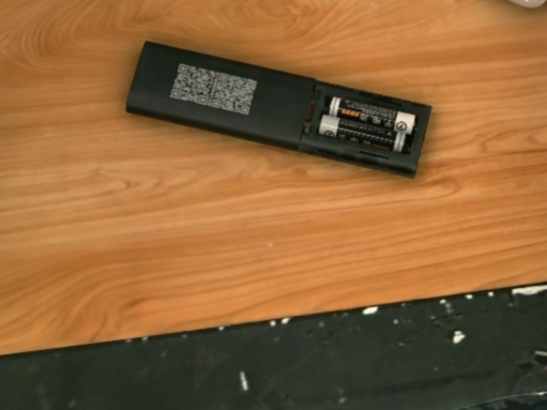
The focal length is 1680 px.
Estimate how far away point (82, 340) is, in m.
0.834
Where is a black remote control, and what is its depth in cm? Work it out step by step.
Pixel: (273, 95)
Endpoints: (133, 75), (423, 142)
Apparent size = sqrt((423 - 133)^2 + (142 - 75)^2) = 298 px
Actual size: about 15.1 cm
Distance = focal length * actual size / apparent size = 1680 * 15.1 / 298 = 85.1 cm
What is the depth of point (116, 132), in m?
0.870
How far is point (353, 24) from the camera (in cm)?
88.0
